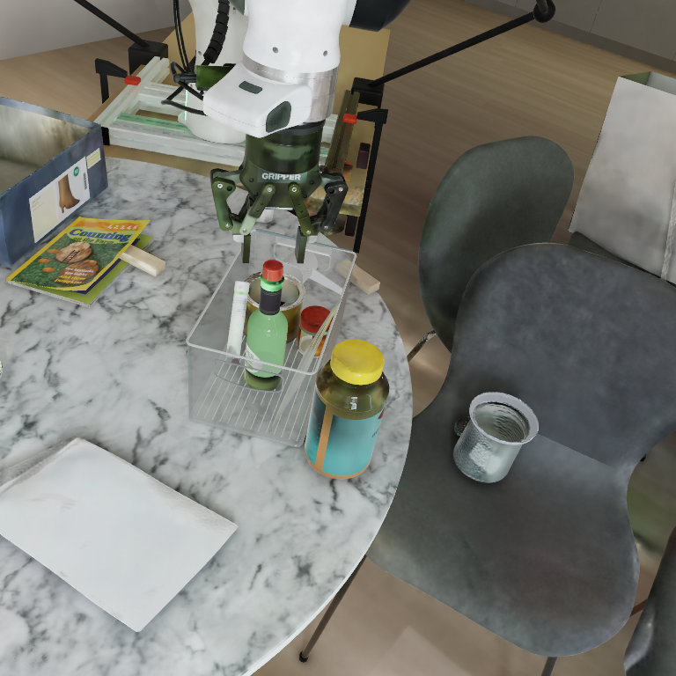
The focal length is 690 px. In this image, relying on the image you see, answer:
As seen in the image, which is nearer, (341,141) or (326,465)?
(326,465)

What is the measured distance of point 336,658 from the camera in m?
1.39

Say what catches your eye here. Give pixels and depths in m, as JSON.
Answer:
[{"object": "wooden block", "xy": [368, 282], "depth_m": 1.078}, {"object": "green bottle", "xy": [272, 350], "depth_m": 0.839}, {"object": "book", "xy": [83, 276], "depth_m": 0.984}, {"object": "silver-grey container", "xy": [478, 457], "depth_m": 1.172}, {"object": "jar", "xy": [344, 445], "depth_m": 0.759}]

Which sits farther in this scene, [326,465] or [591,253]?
[591,253]

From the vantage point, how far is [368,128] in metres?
1.62

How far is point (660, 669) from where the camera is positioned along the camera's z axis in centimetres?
99.3

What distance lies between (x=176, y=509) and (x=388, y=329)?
0.43 meters

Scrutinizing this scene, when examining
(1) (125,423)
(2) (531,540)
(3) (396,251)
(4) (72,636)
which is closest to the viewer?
(4) (72,636)

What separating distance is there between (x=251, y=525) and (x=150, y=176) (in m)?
0.76

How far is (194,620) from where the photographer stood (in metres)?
0.65

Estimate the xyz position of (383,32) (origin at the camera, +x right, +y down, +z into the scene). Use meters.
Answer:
(0.143, -0.967, 2.188)

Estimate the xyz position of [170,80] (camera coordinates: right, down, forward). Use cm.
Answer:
(-40.6, -62.3, 167.5)

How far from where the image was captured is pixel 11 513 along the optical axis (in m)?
0.70

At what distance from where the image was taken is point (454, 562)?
1.07 m

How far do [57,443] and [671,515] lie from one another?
1587mm

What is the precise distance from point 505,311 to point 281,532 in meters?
0.67

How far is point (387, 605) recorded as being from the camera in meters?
1.50

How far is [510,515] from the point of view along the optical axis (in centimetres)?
116.9
